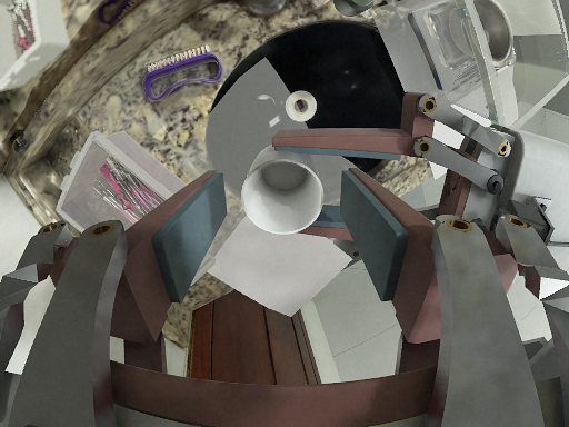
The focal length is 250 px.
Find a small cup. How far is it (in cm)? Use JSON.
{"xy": [281, 178], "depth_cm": 15.2}
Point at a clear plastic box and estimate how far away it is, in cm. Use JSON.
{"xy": [73, 209], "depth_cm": 26.3}
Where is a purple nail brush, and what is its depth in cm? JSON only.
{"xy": [175, 62], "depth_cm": 25.4}
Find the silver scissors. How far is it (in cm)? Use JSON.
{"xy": [150, 202], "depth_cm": 33.4}
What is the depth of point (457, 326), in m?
0.02
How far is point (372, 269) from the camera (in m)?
0.07
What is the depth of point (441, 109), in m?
0.09
